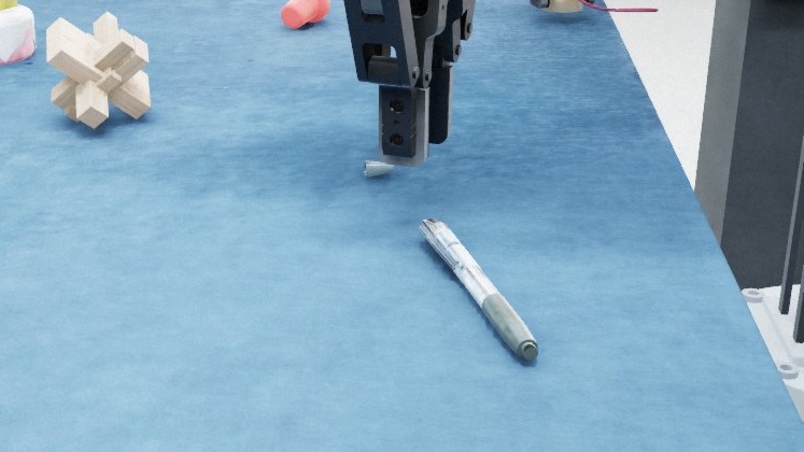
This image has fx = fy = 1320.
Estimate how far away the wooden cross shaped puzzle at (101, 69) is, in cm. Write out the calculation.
Physical size: about 4.6 cm
Endpoints: (65, 74), (146, 65)
Apparent size = sqrt((146 - 65)^2 + (74 - 65)^2) = 81 px
Depth = focal length * physical size / apparent size = 1320 * 4.6 / 81 = 75.0 cm
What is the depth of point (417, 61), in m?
0.570
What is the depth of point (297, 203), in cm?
65.5
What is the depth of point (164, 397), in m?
0.480
